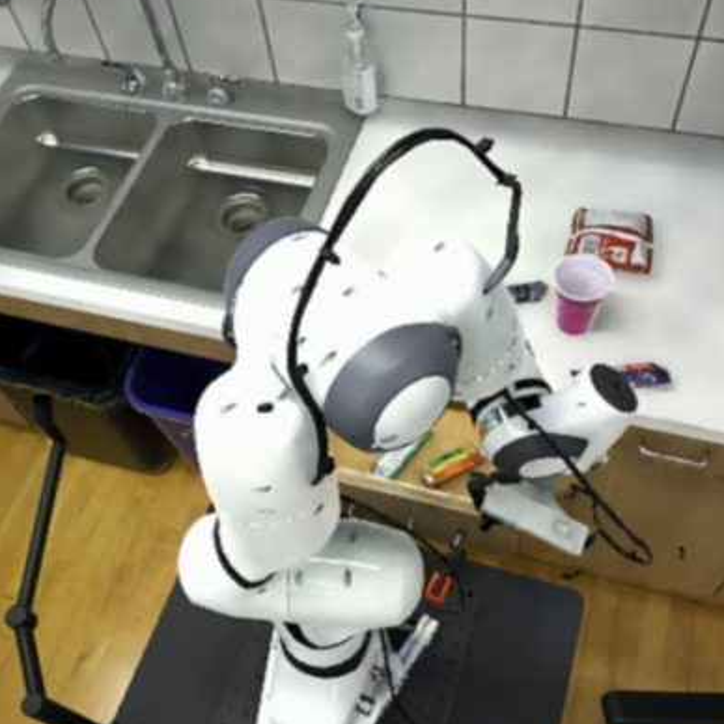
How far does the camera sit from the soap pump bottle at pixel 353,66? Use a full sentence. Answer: The image puts the soap pump bottle at pixel 353,66 at a depth of 5.3 ft.
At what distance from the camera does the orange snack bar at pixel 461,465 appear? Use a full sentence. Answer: The image puts the orange snack bar at pixel 461,465 at a depth of 4.6 ft.
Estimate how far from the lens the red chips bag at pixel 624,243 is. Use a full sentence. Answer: The depth of the red chips bag at pixel 624,243 is 4.6 ft.
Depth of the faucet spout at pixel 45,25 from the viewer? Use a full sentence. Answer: Measured from the camera, the faucet spout at pixel 45,25 is 5.0 ft away.
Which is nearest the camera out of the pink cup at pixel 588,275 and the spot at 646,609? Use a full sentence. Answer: Checking the pink cup at pixel 588,275 against the spot at 646,609, the one with less depth is the pink cup at pixel 588,275.
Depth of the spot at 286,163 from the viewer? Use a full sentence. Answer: From where the picture was taken, the spot at 286,163 is about 5.8 ft away.
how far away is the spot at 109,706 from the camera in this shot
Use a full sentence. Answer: The z-distance from the camera to the spot at 109,706 is 6.3 ft.
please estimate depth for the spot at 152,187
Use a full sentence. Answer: From the viewpoint of this photo, the spot at 152,187 is 5.6 ft away.
